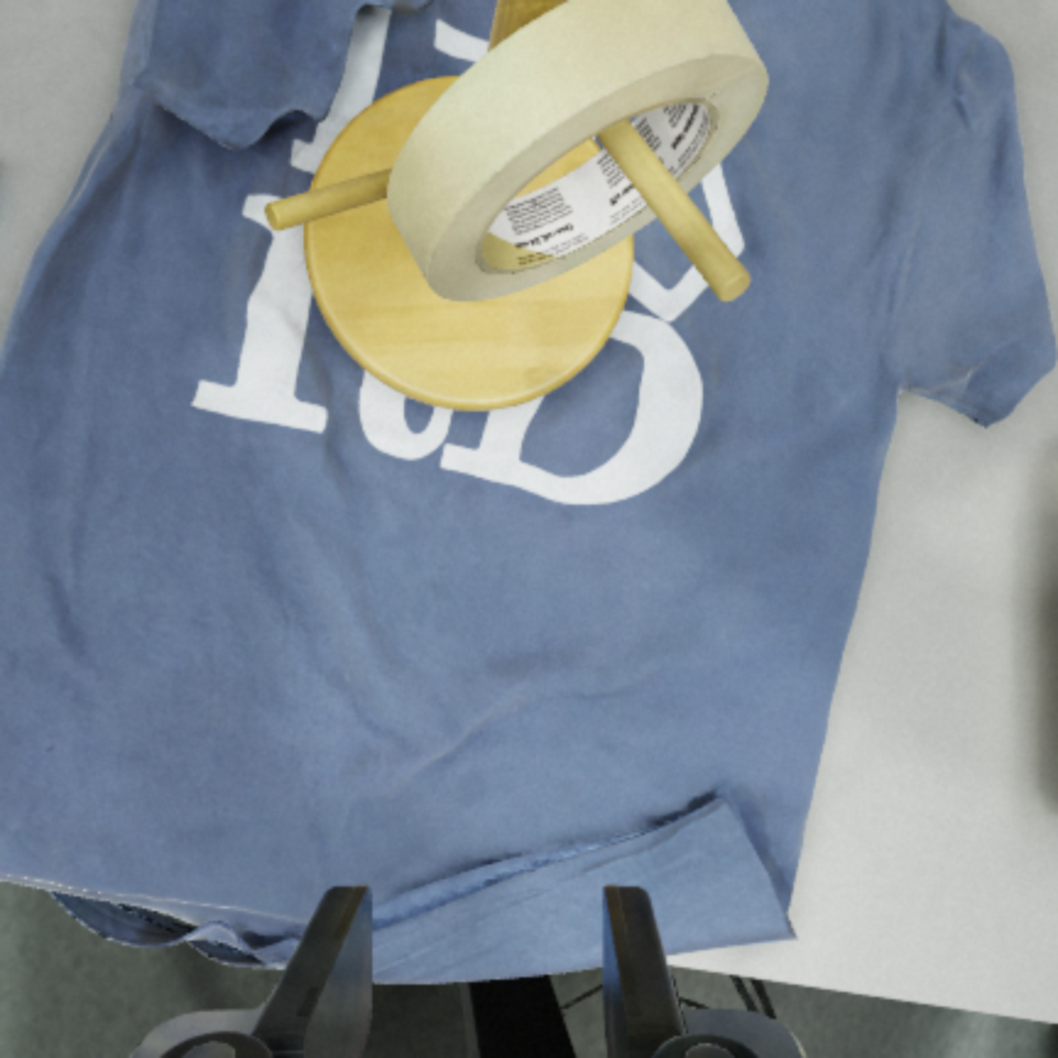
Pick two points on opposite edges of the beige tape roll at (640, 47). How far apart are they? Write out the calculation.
Real size ≈ 10.3 cm
Opposite edges: (406, 244), (739, 22)
Apparent size = sqrt((739 - 406)^2 + (244 - 22)^2) = 400 px
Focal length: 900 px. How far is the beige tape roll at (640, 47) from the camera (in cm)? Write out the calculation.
Depth = focal length * real size / apparent size = 900 * 10.3 / 400 = 23.2 cm
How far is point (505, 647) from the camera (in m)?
0.467
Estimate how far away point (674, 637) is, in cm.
47.8
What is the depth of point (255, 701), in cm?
44.5
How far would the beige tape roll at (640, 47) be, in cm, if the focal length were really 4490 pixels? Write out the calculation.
Depth = focal length * real size / apparent size = 4490 * 10.3 / 400 = 115.6 cm
